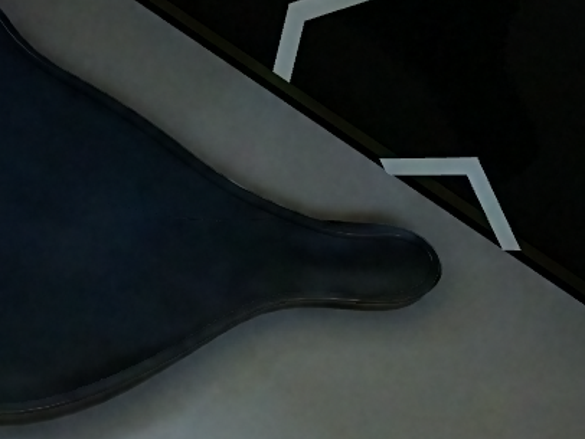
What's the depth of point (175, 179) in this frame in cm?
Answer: 24.1
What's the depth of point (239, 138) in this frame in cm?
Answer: 25.7
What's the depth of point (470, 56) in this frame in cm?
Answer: 22.1
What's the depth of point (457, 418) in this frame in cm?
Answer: 22.3
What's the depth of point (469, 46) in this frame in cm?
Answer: 21.9
